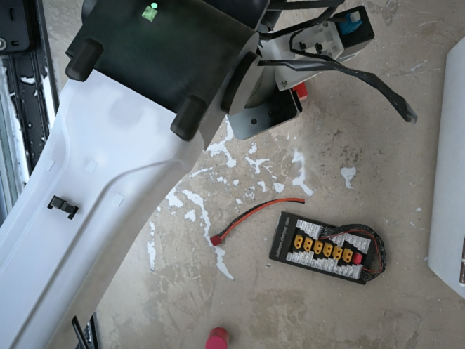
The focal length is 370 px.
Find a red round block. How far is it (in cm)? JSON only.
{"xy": [215, 348], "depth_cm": 49.8}
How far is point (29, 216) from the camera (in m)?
0.16
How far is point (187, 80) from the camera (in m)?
0.17
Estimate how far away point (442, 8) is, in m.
0.49
